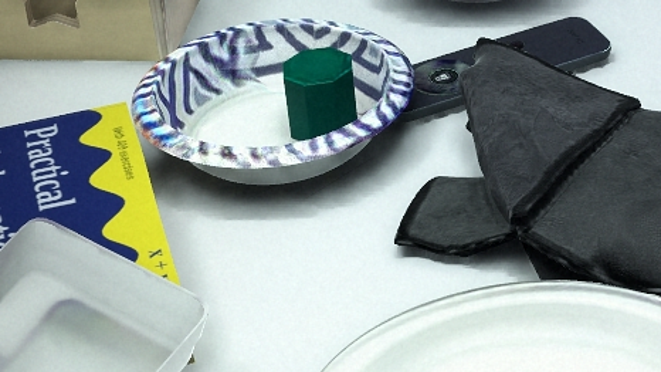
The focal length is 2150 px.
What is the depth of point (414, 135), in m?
1.176
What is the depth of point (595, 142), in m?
1.090
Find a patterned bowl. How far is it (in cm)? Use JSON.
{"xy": [224, 93], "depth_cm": 121.4}
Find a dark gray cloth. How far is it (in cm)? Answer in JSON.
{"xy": [565, 151], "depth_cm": 108.3}
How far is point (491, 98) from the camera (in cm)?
111.9
